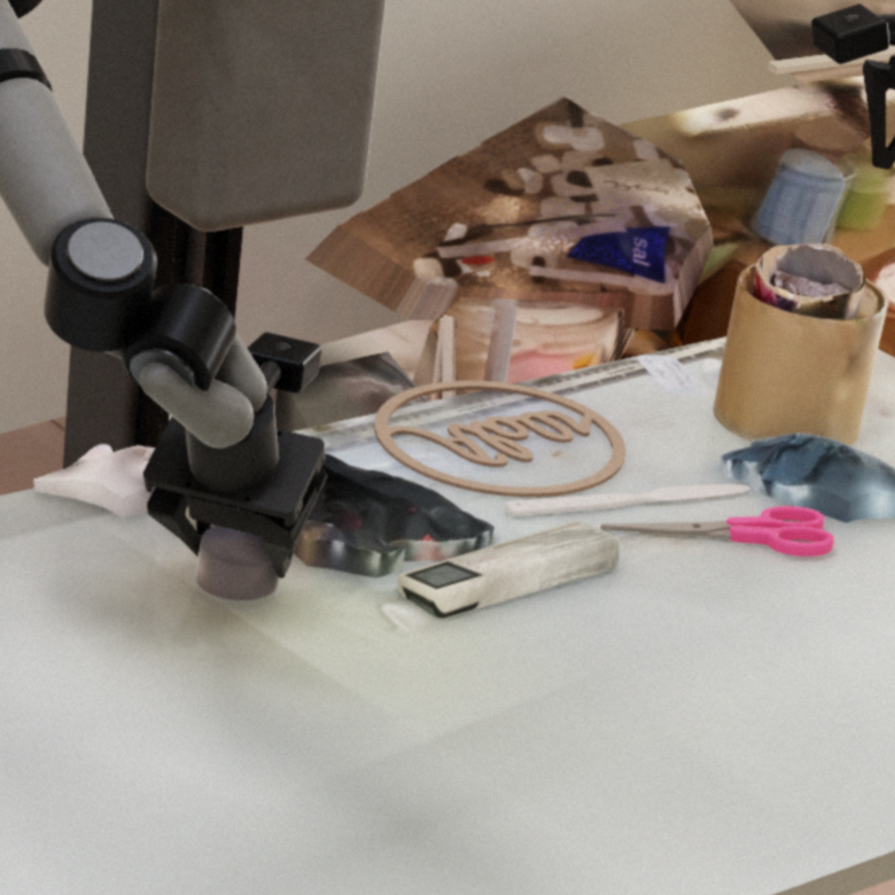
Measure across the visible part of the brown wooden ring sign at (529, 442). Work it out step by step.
Actual size ≈ 18.5 cm
Opposite edges: (375, 421), (625, 456)
Size in pixels = sqrt((625 - 375)^2 + (456 - 421)^2) = 252 px
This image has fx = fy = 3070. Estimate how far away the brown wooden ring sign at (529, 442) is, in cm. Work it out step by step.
Distance = focal length * actual size / size in pixels = 3070 * 18.5 / 252 = 225.4 cm
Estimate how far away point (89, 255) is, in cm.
182.7
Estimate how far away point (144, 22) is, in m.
2.44
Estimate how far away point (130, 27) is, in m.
2.46
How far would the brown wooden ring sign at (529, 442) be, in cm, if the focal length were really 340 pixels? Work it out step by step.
Distance = focal length * actual size / size in pixels = 340 * 18.5 / 252 = 25.0 cm
